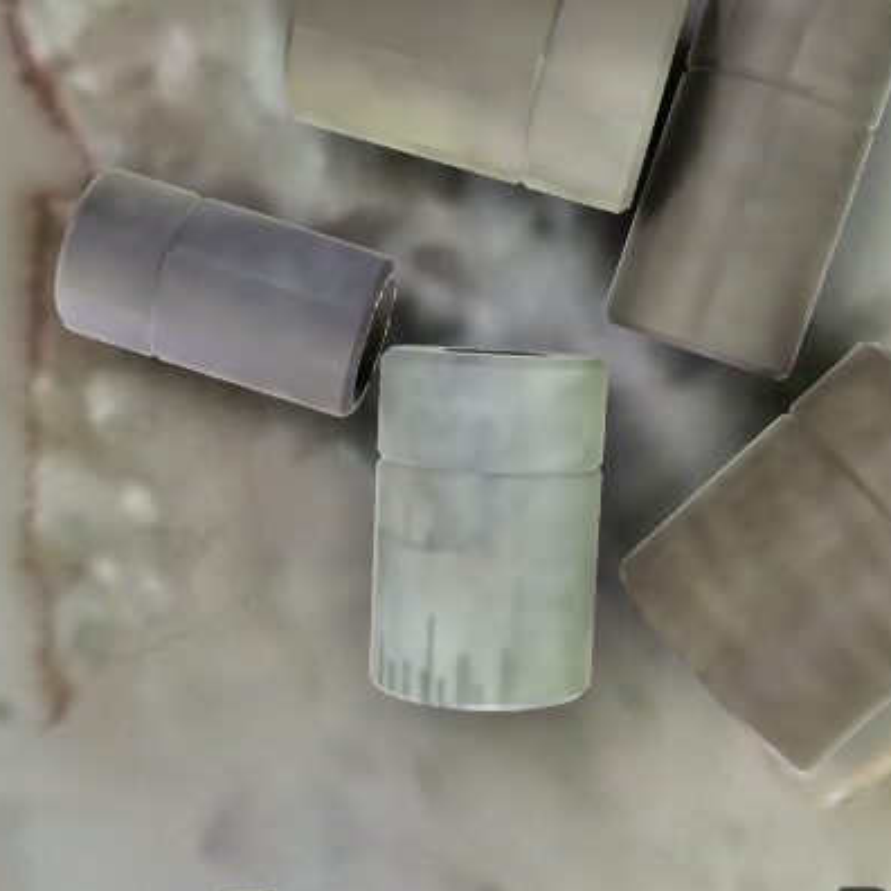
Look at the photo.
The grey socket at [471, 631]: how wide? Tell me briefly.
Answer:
Something like 2.4 cm.
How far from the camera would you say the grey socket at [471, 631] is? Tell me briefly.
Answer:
It's about 17.3 cm away.
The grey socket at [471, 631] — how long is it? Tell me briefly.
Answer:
Best guess, 3.9 cm.
